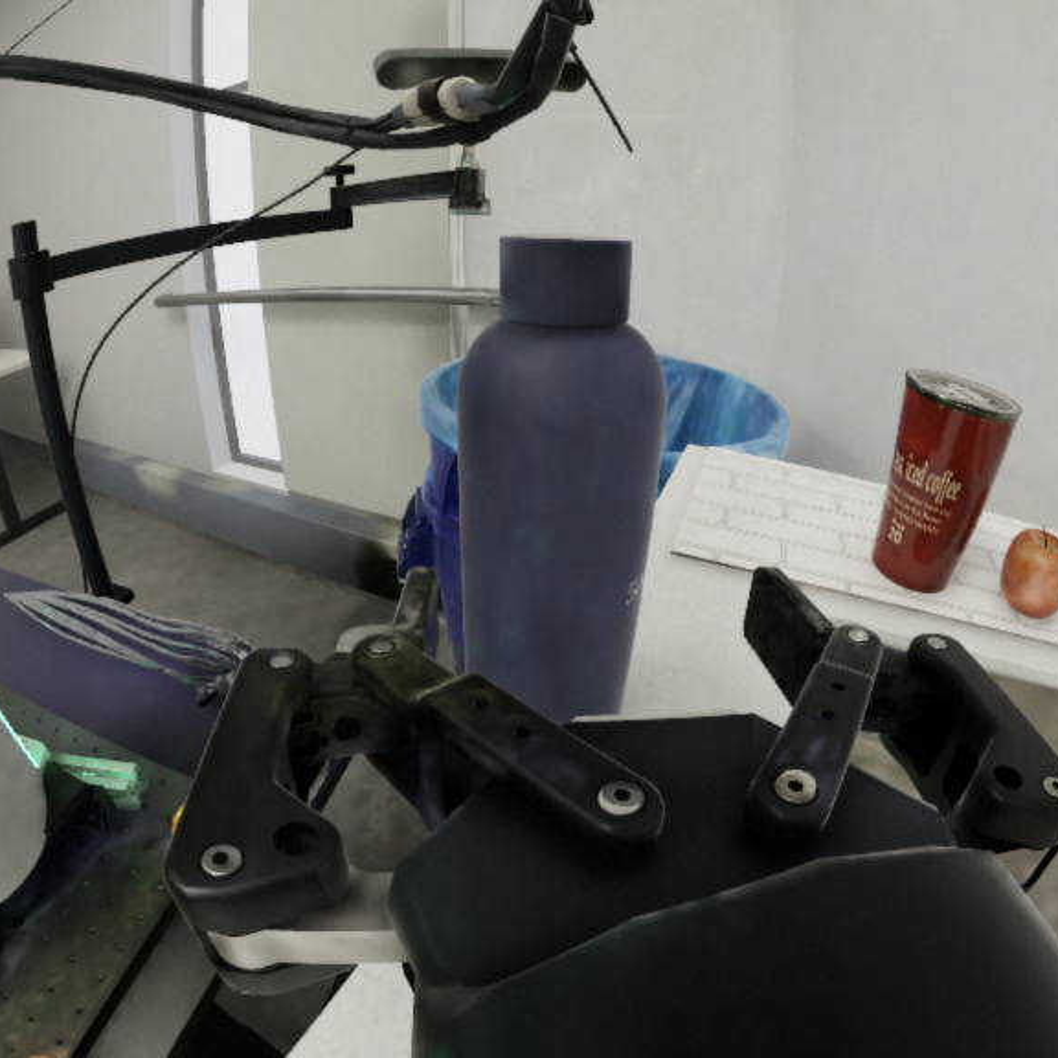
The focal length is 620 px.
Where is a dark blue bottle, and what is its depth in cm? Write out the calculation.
Location: (559, 641)
Edges: (459, 518), (651, 527)
Apparent span = sqrt((651 - 459)**2 + (527 - 518)**2) = 192 px
Physical span ~ 6.7 cm
Distance = focal length * physical span / apparent span = 620 * 6.7 / 192 = 21.6 cm
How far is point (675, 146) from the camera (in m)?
0.956
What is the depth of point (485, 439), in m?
0.189
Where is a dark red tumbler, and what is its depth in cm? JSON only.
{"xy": [945, 482], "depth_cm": 32.0}
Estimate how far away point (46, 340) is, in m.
0.464
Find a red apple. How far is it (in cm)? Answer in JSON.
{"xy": [1042, 577], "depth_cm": 30.4}
